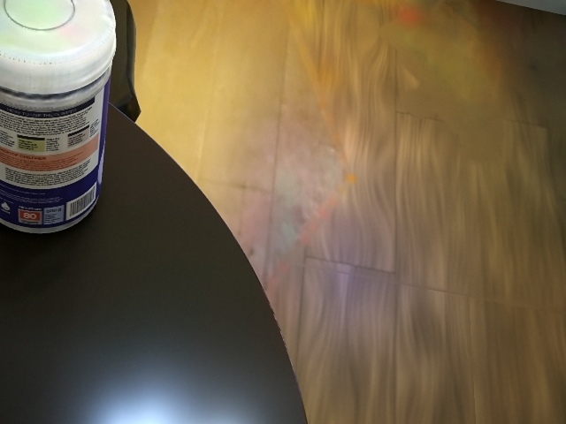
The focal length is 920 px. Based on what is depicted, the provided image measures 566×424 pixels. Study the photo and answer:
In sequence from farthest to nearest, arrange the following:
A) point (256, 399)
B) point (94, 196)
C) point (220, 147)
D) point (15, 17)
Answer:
point (220, 147), point (94, 196), point (256, 399), point (15, 17)

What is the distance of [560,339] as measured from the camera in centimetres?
176.3

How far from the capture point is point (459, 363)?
1684mm

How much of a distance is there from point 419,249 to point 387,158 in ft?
0.762

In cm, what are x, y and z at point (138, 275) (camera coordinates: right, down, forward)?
(-12.3, 5.4, 78.5)

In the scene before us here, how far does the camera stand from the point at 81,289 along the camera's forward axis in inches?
30.13

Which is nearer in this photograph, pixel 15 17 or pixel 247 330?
pixel 15 17

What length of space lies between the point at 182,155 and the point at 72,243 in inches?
41.67

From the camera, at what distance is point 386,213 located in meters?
1.860

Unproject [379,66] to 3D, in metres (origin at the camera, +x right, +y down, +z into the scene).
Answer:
(0.223, -0.335, 2.116)

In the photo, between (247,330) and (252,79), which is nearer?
(247,330)

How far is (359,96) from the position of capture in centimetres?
204.4

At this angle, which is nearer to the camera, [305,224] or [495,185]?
[305,224]

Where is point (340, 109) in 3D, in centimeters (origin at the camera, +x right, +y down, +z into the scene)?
(12.6, -22.3, 200.7)

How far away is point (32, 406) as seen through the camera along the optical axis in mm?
697

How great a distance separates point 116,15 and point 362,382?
0.752 meters

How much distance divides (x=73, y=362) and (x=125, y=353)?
41mm

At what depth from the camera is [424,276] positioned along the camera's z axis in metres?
1.785

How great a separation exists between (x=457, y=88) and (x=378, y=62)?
0.192m

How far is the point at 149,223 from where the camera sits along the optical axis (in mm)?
819

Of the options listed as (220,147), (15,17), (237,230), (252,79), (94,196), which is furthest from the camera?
(252,79)

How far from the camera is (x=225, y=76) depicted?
1995 mm

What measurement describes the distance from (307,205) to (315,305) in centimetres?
23.0
